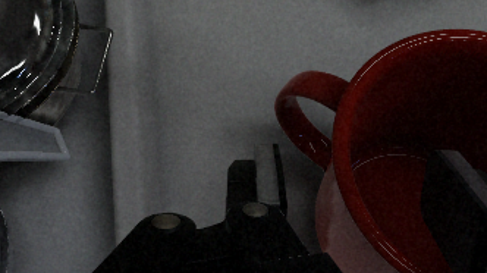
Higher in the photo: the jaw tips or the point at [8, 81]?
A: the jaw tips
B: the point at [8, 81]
B
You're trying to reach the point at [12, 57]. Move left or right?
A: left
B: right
A
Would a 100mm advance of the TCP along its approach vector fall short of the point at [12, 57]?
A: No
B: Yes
A
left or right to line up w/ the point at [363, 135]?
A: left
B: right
B
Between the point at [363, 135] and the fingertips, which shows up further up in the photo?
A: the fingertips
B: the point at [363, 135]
B
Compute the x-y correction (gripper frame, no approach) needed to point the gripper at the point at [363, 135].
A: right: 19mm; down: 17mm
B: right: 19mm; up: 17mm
A
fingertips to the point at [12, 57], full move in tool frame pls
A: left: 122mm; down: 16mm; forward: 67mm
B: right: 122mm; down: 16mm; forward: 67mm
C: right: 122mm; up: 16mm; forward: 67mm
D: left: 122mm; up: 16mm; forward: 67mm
D
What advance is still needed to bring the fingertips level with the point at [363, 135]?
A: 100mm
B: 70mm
B
